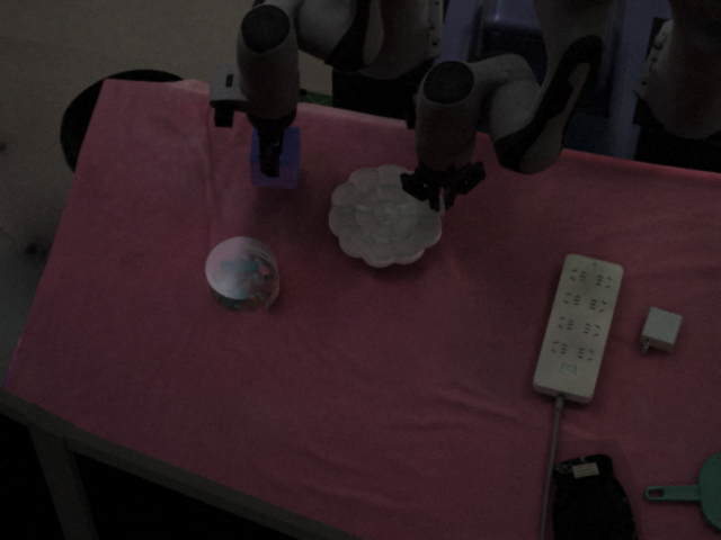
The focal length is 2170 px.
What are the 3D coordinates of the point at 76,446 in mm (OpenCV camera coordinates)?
(-271, 168, 2074)

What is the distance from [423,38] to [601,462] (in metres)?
0.746

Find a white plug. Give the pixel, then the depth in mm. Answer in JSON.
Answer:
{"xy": [667, 327], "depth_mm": 3228}

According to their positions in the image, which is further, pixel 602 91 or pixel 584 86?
pixel 602 91

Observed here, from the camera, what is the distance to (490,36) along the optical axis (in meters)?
3.503

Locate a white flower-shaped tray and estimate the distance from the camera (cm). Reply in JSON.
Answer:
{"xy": [367, 205], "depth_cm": 332.3}

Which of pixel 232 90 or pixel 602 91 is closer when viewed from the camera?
pixel 232 90

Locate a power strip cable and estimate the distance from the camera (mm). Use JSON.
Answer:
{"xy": [558, 404], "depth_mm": 3179}

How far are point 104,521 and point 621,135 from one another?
180.9 centimetres

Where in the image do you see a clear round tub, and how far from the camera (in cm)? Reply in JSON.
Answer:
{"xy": [246, 309], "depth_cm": 324.9}

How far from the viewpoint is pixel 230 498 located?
6.677 feet

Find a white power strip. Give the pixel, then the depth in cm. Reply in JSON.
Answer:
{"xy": [570, 353], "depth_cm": 320.7}

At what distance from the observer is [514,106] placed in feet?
9.943

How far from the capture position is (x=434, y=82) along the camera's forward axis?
3.016 m

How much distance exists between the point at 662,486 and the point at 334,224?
2.079 ft

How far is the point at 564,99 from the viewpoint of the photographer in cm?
296.2

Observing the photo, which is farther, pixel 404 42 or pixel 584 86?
pixel 404 42

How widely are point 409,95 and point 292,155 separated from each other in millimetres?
295

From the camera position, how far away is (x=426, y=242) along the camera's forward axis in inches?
129.34

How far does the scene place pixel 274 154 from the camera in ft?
10.488

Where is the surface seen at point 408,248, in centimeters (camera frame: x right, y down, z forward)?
(7.2, -3.3, 329.0)

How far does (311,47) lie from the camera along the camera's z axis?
10.115ft
